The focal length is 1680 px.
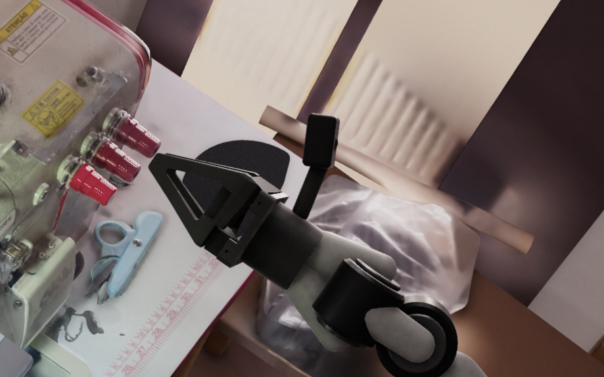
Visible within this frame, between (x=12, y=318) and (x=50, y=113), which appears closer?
(x=50, y=113)

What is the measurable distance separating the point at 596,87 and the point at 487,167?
21.6 centimetres

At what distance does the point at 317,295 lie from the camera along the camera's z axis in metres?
1.315

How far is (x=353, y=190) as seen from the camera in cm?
203.8

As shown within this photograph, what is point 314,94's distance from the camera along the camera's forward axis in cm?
223.5

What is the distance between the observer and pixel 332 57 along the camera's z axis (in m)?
2.177

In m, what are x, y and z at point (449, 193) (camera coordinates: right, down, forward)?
(0.196, 0.007, 2.220)

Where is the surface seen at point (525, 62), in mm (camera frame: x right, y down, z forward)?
(270, -153, 2030)

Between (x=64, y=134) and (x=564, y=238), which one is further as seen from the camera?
(x=564, y=238)

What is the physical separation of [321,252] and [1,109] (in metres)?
0.271

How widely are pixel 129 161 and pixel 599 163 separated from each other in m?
0.896

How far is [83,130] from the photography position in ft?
4.335

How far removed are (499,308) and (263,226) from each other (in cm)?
79.5

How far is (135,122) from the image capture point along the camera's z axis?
135.2cm

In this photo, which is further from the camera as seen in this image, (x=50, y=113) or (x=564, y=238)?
(x=564, y=238)

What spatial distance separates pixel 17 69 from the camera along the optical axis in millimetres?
1314

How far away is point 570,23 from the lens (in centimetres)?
196.4

